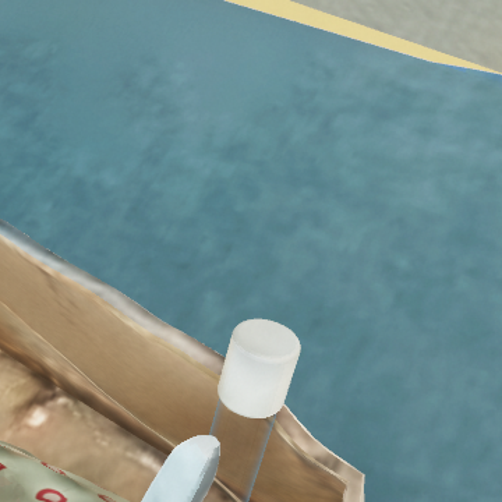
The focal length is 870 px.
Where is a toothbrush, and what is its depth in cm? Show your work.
Location: (191, 455)
Opposite edges: (164, 461), (210, 487)
Apparent span = sqrt((210 - 164)^2 + (487 - 461)^2) = 53 px
True span: about 1.5 cm
Depth = focal length * true span / apparent span = 870 * 1.5 / 53 = 24.6 cm
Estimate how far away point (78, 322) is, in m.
0.29
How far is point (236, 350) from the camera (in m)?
0.23
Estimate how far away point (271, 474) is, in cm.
28.8
